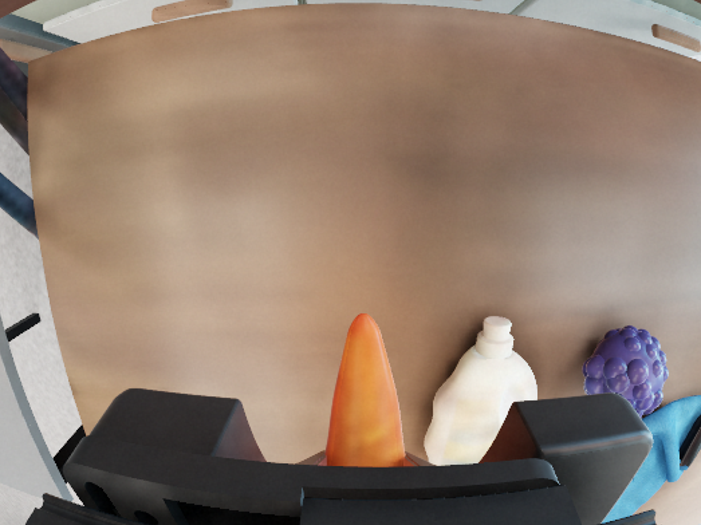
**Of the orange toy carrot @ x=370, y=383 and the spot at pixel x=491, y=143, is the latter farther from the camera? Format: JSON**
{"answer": true}

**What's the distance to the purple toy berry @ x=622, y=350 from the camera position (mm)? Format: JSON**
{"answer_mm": 170}

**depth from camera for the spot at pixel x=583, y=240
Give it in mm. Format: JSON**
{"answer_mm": 188}

